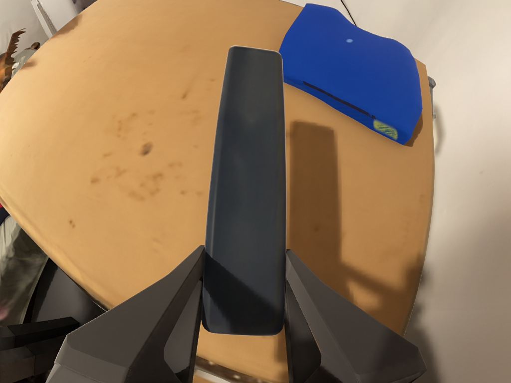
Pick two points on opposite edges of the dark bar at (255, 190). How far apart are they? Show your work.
True span ≈ 3.6 cm
Opposite edges: (209, 188), (286, 192)
Span in the image = √((286 − 209)² + (192 − 188)²) = 77 px
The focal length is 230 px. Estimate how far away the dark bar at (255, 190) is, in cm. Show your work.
Depth = focal length × true span / span in the image = 230 × 3.6 / 77 = 10.8 cm
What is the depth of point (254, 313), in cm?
8.9
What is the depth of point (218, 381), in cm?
49.1
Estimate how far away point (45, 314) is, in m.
0.60
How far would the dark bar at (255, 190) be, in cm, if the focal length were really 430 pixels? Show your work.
Depth = focal length × true span / span in the image = 430 × 3.6 / 77 = 20.1 cm
